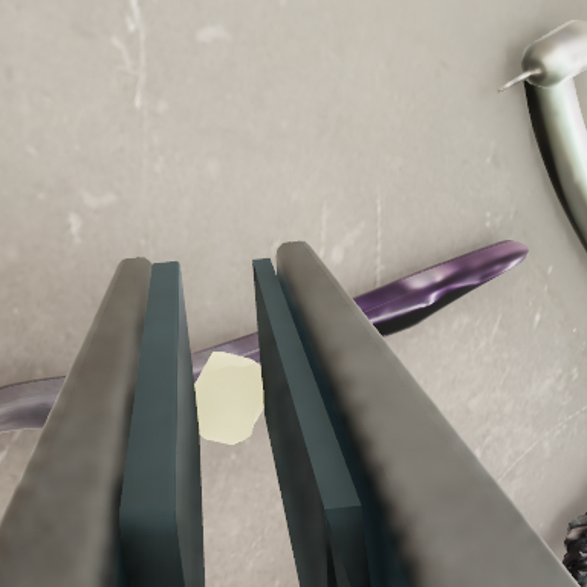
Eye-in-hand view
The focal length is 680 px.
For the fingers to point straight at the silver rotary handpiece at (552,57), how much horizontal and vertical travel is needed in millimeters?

79 mm to the right, 28 mm up

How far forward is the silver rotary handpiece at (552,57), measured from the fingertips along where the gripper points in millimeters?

86 mm

